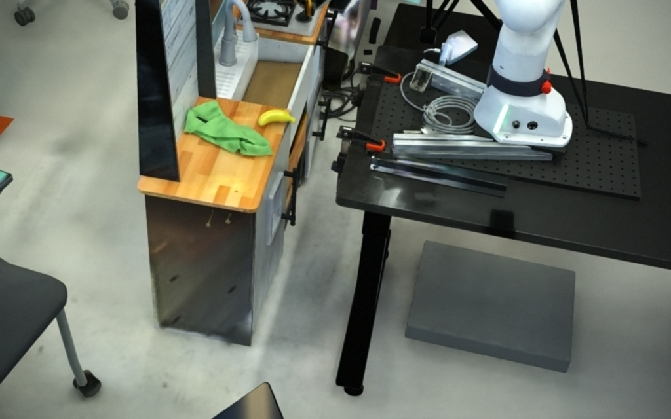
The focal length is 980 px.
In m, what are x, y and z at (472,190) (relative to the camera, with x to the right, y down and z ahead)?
(0.297, -0.042, 2.126)

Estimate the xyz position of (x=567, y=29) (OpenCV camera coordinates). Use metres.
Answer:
(0.950, -0.738, 4.014)

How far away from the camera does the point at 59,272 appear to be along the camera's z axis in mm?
2839

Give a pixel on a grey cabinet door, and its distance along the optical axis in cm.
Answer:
(273,223), 261.4 cm

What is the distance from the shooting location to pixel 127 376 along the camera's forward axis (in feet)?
8.508

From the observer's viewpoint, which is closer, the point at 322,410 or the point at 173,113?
the point at 173,113

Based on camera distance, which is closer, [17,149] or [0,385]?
[0,385]

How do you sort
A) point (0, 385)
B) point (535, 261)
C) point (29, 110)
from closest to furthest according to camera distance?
point (0, 385) → point (535, 261) → point (29, 110)

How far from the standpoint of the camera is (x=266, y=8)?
2.867 m

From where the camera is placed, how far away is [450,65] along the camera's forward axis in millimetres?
2470

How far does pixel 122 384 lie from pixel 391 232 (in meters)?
0.970

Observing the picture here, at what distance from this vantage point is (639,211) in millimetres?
2124

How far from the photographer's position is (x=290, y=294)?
9.343ft

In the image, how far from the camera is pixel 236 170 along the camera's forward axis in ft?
7.776

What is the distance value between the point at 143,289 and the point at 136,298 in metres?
0.036

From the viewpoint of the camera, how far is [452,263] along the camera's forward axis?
2.908 m

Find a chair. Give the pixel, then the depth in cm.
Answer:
(21,326), 211.2 cm

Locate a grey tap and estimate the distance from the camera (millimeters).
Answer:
(250, 35), 2534 millimeters

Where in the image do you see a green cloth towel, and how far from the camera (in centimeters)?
[209, 128], 244.3 centimeters

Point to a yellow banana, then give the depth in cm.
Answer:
[271,114], 249.1 cm

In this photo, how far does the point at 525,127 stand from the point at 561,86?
0.331m

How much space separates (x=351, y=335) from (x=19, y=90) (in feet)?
5.245
